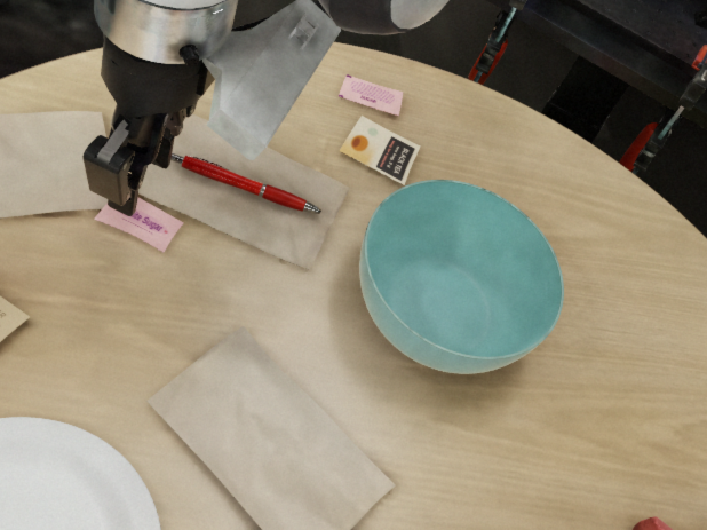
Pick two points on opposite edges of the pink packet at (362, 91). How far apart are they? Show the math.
Actual span ≈ 6.2 cm
Edges: (342, 85), (401, 104)
Apparent span = √((401 − 342)² + (104 − 85)²) = 62 px
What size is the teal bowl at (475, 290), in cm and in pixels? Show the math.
Actual span ≈ 17.0 cm
Edges: (382, 202), (531, 351)
Apparent span = √((531 − 382)² + (351 − 202)²) = 211 px
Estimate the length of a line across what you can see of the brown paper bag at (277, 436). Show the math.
Actual span ≈ 9.5 cm
Edges: (225, 487), (315, 401)
Apparent span = √((315 − 225)² + (487 − 401)²) = 124 px
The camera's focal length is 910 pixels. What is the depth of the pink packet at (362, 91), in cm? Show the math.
Distance from the camera = focal length × actual span ÷ apparent span = 910 × 6.2 ÷ 62 = 91.0 cm
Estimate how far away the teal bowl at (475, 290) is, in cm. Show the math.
Distance from the camera = focal length × actual span ÷ apparent span = 910 × 17.0 ÷ 211 = 73.3 cm
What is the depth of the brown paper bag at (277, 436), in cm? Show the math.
Distance from the camera = focal length × actual span ÷ apparent span = 910 × 9.5 ÷ 124 = 69.7 cm
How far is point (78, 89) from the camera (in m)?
0.81
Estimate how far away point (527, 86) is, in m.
2.16
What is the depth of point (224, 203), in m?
0.78
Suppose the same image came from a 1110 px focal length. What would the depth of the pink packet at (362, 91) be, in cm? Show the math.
Distance from the camera = focal length × actual span ÷ apparent span = 1110 × 6.2 ÷ 62 = 111.0 cm
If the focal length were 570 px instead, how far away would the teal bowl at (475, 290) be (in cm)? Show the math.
Distance from the camera = focal length × actual span ÷ apparent span = 570 × 17.0 ÷ 211 = 45.9 cm
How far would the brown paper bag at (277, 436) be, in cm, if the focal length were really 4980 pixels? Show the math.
Distance from the camera = focal length × actual span ÷ apparent span = 4980 × 9.5 ÷ 124 = 381.5 cm
